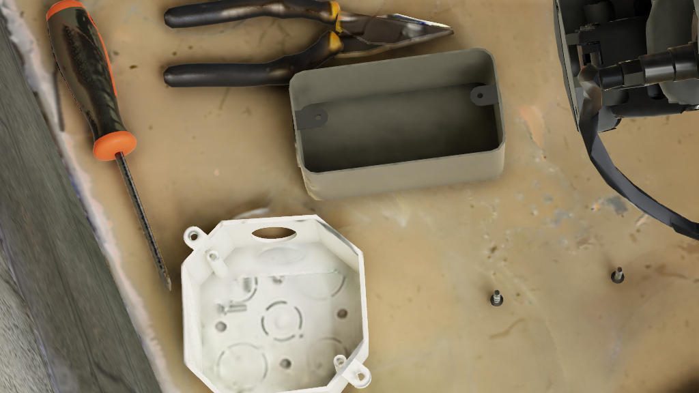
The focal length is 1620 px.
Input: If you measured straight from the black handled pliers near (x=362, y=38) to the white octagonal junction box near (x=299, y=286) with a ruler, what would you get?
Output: ~138 mm
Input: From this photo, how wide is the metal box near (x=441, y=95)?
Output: ~67 mm
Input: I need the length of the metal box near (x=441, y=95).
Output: ~110 mm
